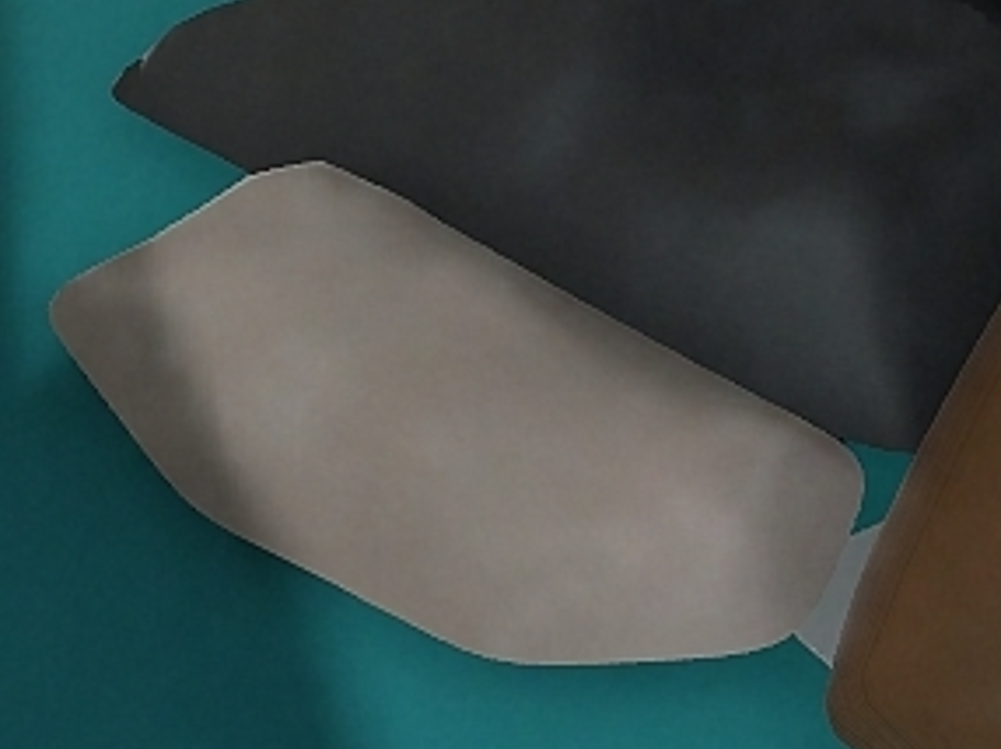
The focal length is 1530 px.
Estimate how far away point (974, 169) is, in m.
0.187
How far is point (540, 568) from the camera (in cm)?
15.8
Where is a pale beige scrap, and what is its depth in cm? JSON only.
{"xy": [432, 355], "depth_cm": 16.8}
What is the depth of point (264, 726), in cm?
16.1
